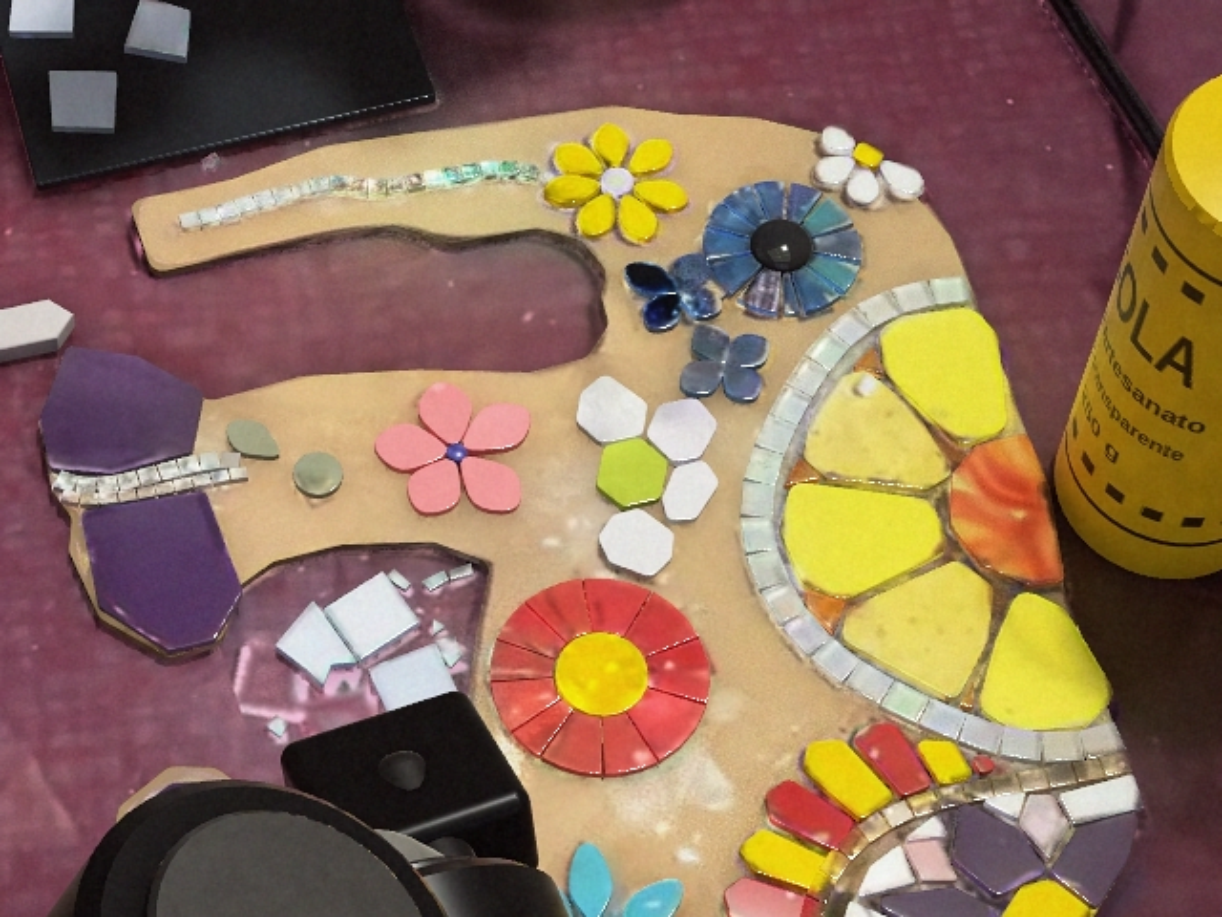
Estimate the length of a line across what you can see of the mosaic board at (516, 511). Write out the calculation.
Real size ≈ 27.7 cm
Edge pixels: (63, 511), (1053, 511)
Size in pixels = 1053 - 63 = 990 px
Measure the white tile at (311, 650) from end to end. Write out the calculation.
Real size ≈ 1.5 cm
Edge pixels: (292, 664), (335, 633)
Size in pixels = sqrt((335 - 292)^2 + (664 - 633)^2) = 53 px
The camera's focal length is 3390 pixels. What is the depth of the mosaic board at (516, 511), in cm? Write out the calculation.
Distance = focal length * real size / size in pixels = 3390 * 27.7 / 990 = 94.9 cm
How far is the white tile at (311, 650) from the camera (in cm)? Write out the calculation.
Distance = focal length * real size / size in pixels = 3390 * 1.5 / 53 = 95.9 cm
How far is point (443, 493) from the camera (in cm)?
94.4
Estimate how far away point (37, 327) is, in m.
0.960
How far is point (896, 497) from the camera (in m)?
0.955
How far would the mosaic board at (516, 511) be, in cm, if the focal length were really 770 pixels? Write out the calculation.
Distance = focal length * real size / size in pixels = 770 * 27.7 / 990 = 21.5 cm
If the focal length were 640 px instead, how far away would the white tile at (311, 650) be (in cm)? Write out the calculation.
Distance = focal length * real size / size in pixels = 640 * 1.5 / 53 = 18.1 cm
